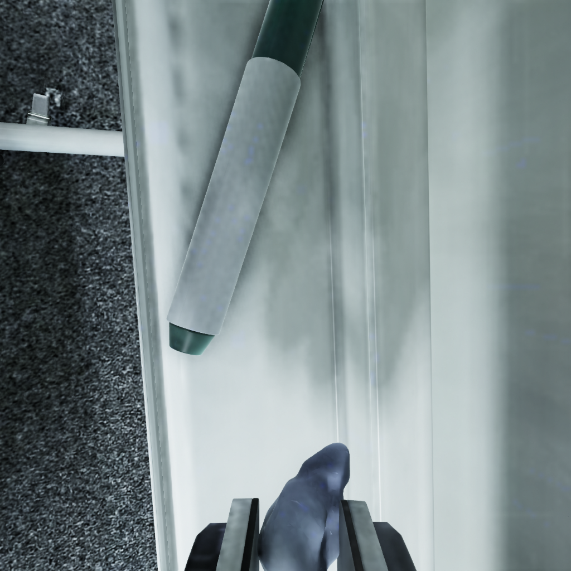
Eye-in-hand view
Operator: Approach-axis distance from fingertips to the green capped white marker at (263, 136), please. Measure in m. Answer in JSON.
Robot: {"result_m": 0.035}
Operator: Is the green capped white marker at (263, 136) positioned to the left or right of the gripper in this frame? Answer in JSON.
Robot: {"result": "left"}
